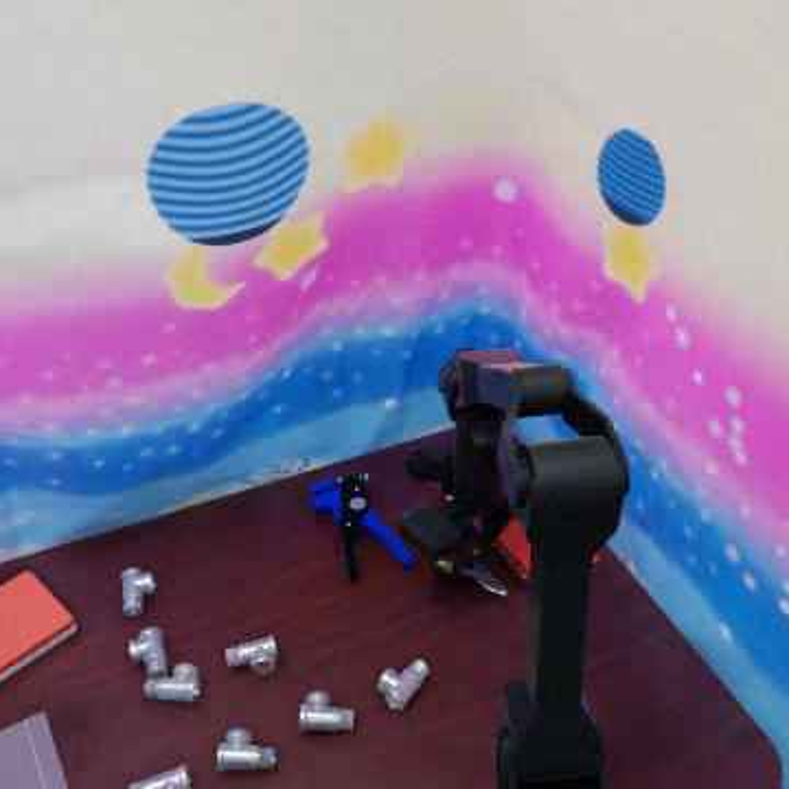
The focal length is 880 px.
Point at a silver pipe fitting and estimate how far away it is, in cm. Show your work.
Position in the image: (183, 691)
Endpoints: (144, 683), (199, 683)
Size in the image = 199 − 144 = 55 px
Actual size ≈ 5.8 cm
Depth = focal length × actual size / size in the image = 880 × 5.8 / 55 = 92.8 cm
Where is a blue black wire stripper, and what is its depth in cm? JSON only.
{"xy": [347, 492], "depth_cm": 112.6}
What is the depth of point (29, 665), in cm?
94.6
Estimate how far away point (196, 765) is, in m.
0.858
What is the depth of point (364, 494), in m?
1.122
